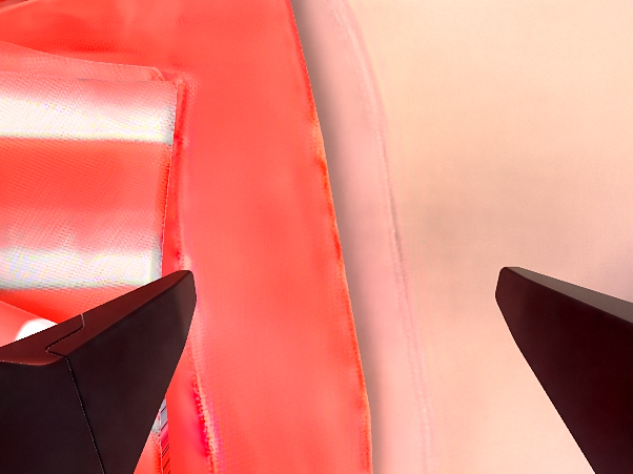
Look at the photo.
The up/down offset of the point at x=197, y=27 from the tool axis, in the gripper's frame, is 3.2 inches up.
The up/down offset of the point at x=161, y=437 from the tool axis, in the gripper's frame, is 4.6 inches down.
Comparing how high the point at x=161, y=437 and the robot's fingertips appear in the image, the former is lower.
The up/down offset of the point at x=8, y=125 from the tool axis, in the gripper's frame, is 1.3 inches up.
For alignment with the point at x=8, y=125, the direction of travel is left.
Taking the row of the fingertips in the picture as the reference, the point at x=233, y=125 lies above it.
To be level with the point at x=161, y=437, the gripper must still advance 1.8 inches.
